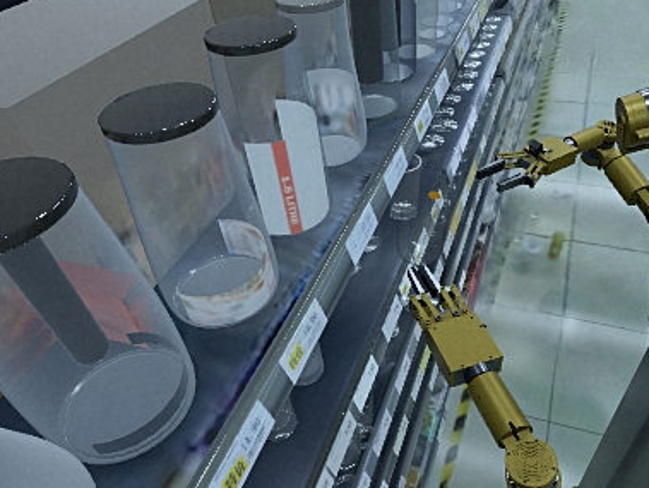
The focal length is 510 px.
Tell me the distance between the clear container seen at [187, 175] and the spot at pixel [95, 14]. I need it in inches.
About 11.6 in.
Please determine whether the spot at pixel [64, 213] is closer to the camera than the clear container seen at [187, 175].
Yes.
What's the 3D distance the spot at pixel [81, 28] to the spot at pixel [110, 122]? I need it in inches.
About 8.1 in.
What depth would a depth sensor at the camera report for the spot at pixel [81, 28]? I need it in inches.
About 22.5 in.
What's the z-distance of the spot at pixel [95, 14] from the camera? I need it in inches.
About 23.9 in.
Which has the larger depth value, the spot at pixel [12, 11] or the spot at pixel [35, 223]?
The spot at pixel [12, 11].
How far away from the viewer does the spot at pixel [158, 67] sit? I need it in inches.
About 22.4 in.
